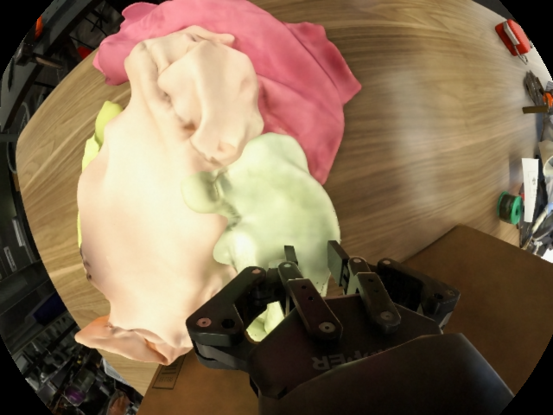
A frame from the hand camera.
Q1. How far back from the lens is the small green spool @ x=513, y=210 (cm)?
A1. approximately 17.6cm

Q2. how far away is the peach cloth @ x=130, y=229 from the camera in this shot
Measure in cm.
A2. approximately 12.7cm

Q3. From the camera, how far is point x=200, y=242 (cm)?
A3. approximately 13.7cm

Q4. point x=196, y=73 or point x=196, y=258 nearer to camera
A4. point x=196, y=73

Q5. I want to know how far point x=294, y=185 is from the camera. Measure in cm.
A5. approximately 15.1cm

